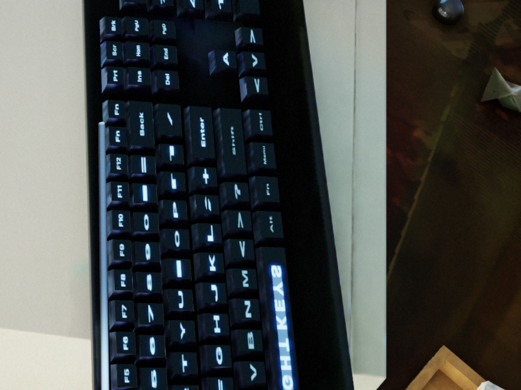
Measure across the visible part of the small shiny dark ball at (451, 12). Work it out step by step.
Physical size ≈ 2.7 cm
Edges: (432, 12), (463, 12)
Size in the image = 463 − 432 = 31 px
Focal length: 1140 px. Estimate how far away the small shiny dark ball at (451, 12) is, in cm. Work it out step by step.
Distance = focal length × physical size ÷ size in the image = 1140 × 2.7 ÷ 31 = 99.3 cm
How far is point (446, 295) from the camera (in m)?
0.862
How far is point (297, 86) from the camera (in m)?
0.653
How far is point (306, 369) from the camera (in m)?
0.577
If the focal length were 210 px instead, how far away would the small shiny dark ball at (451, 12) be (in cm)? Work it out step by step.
Distance = focal length × physical size ÷ size in the image = 210 × 2.7 ÷ 31 = 18.3 cm
